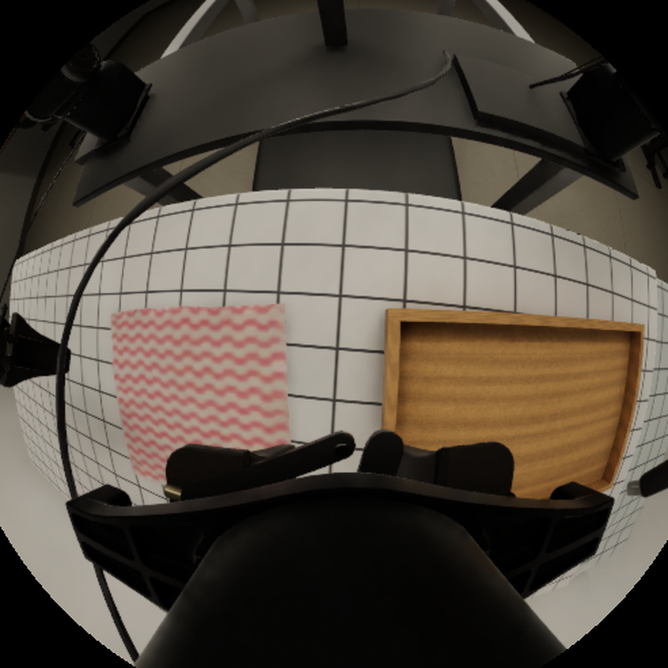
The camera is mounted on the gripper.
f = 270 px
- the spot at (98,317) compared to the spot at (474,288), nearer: The spot at (474,288).
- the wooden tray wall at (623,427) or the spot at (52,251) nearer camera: The wooden tray wall at (623,427).
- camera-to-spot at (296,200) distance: 19.8 cm.
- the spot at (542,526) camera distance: 3.5 cm.
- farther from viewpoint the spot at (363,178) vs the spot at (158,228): The spot at (363,178).
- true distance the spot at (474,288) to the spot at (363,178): 64.1 cm.
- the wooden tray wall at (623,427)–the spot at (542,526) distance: 29.9 cm.
